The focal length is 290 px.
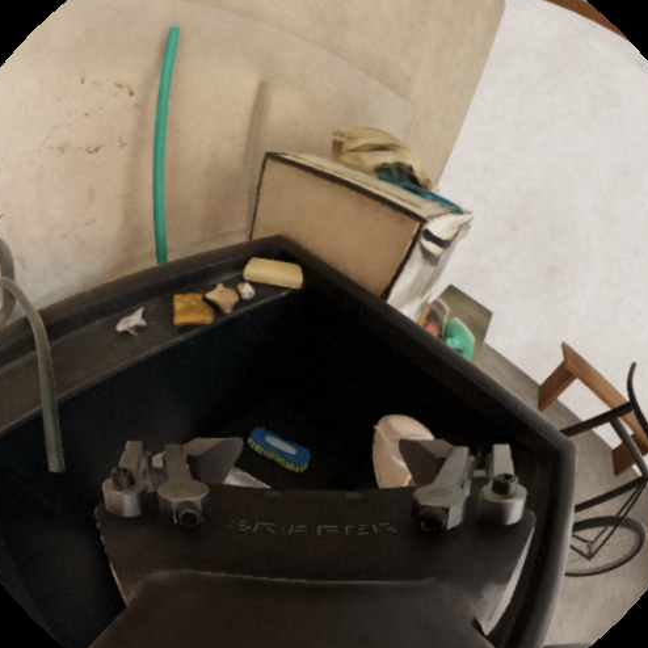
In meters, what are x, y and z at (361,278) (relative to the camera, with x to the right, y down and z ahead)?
(0.057, -0.069, 0.433)

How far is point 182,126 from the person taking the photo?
455 mm

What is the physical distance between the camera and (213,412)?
0.434 metres

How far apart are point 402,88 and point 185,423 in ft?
4.496

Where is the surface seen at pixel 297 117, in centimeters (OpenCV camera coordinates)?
(-7.7, -58.2, 66.0)

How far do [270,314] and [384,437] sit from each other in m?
0.237

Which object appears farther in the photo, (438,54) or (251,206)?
(438,54)

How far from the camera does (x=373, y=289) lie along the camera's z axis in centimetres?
42.7

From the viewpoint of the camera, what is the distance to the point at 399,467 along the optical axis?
0.274m

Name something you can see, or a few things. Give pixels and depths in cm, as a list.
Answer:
- beige box (315, 214): 43.9 cm
- teal pole (159, 158): 39.8 cm
- beige bundled cloth (387, 156): 45.0 cm
- grey-green hose (53, 467): 11.4 cm
- crumpled fabric (419, 190): 51.4 cm

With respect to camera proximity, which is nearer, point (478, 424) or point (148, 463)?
point (148, 463)

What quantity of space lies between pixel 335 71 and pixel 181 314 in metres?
0.830

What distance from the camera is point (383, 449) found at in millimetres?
316

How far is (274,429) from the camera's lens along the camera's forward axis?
520mm

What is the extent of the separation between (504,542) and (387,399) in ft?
1.333

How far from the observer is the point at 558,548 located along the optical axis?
6.22 inches

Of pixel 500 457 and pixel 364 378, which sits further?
pixel 364 378

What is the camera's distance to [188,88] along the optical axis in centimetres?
39.9
